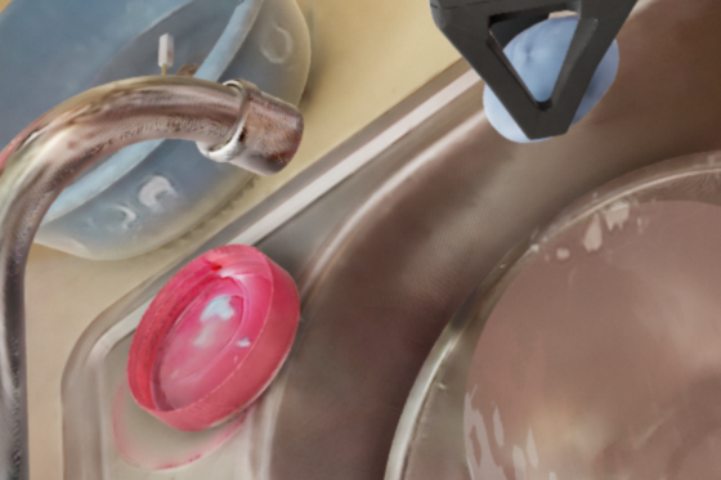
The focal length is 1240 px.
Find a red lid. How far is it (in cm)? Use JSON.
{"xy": [182, 355], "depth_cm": 59.6}
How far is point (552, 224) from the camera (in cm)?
61.9
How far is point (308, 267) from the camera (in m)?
0.590
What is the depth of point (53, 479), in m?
0.589
